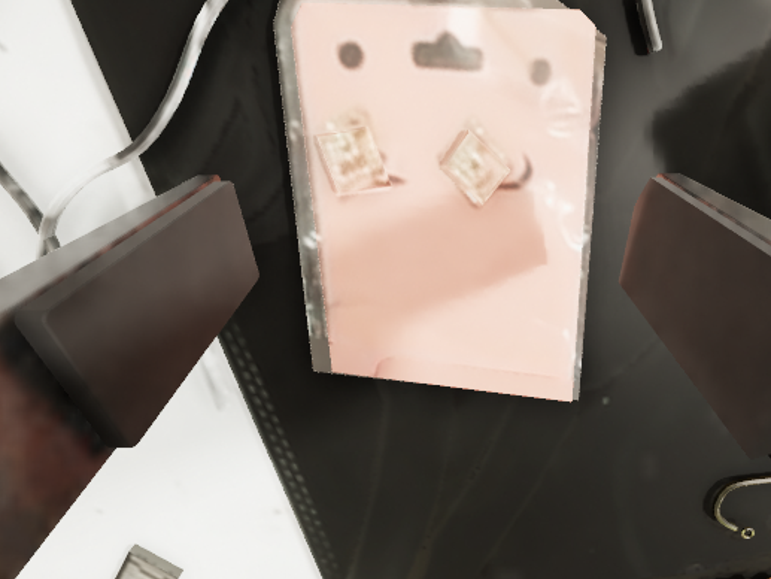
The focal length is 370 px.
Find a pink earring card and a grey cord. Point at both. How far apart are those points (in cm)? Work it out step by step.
Pink earring card: at (433, 26), depth ≈ 9.1 cm
Grey cord: at (140, 142), depth ≈ 9.7 cm
Difference in the image plane ≈ 8.1 cm
Depth difference = 9.7 - 9.1 = 0.6 cm
Distance = √(difference in the image plane² + depth difference²) = √(8.1² + 0.6²) = 8.1 cm
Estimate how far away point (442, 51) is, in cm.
9.2
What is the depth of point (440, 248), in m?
0.101
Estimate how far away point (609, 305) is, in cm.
10.9
